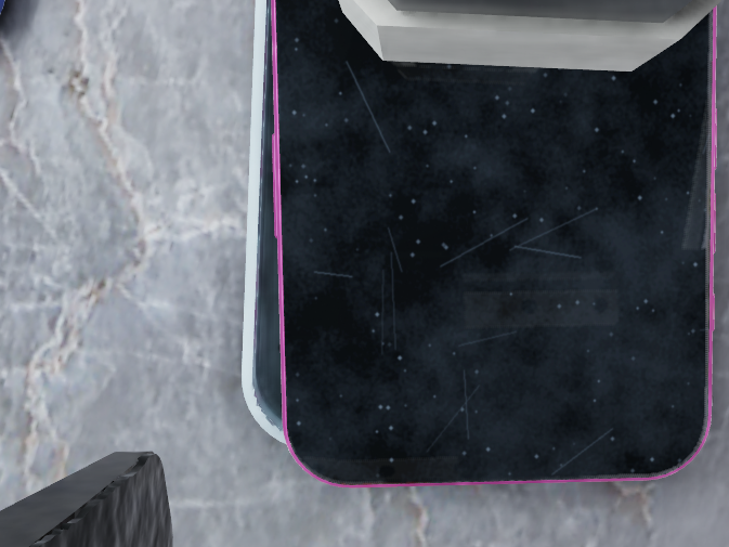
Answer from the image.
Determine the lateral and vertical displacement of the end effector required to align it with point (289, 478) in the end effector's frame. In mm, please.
46 left, 49 down
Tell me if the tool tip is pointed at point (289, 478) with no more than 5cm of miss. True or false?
false
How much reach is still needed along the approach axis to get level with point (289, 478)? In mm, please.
70
